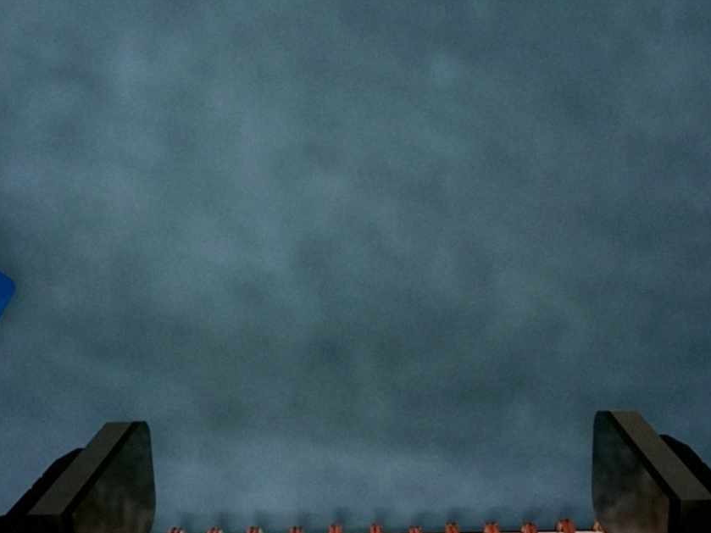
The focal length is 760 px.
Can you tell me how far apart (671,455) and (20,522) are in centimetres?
9.8

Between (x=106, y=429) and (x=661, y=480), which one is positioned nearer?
(x=661, y=480)

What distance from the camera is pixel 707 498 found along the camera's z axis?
0.350ft

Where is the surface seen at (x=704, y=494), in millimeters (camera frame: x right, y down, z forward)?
(51, 33, 108)

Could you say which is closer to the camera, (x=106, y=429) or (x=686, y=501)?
(x=686, y=501)

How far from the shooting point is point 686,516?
0.351 ft

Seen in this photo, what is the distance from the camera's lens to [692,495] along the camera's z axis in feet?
0.35

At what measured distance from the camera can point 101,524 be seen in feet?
0.39

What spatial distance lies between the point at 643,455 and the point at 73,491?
8.9cm

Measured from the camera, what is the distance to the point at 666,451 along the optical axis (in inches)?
4.80

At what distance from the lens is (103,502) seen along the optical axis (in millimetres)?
121

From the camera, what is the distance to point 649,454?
0.12 metres

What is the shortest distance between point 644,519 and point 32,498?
97 mm

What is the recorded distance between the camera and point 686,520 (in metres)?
0.11

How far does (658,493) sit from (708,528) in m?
0.01

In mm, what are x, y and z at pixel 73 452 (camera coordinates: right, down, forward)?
(-51, 34, 139)

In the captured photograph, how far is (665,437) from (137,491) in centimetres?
9.7

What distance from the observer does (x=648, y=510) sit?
0.378 feet

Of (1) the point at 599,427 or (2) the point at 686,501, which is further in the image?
(1) the point at 599,427

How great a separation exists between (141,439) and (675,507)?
0.303ft

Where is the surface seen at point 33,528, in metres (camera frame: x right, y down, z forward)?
(-0.044, 0.036, 0.104)
